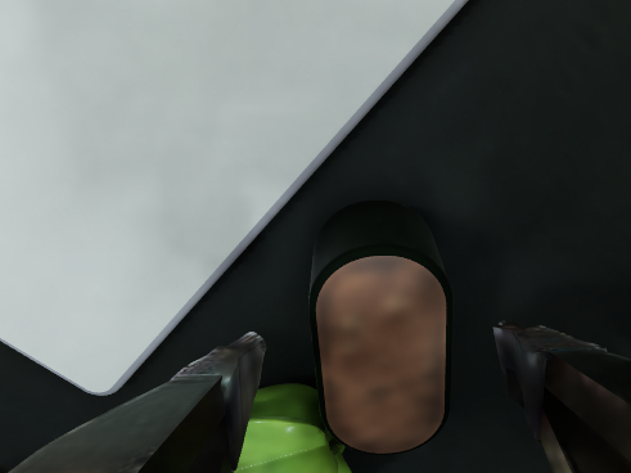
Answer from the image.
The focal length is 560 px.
Give me the range from the camera to point column 189, row 192. (Unit: m) Answer in JSON. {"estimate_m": 0.158}
Checking: how far is point column 138, row 472 from my camera right now, in m? Answer in JSON. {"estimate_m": 0.076}
Find the distance between point column 103, row 343 and the camera. (Unit: m) Answer in JSON. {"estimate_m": 0.182}
Find the depth of point column 45, row 166. (Unit: m) Answer in JSON. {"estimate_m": 0.157}
how far is point column 189, row 192 from point column 181, row 198 in real life
(Unit: m) Answer in JSON. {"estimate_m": 0.003}
Give me the depth of point column 181, row 198. (Unit: m) Answer in JSON. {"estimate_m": 0.159}
If I'm looking through this camera, how far away is point column 384, row 327, in m? Answer in JSON. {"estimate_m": 0.142}
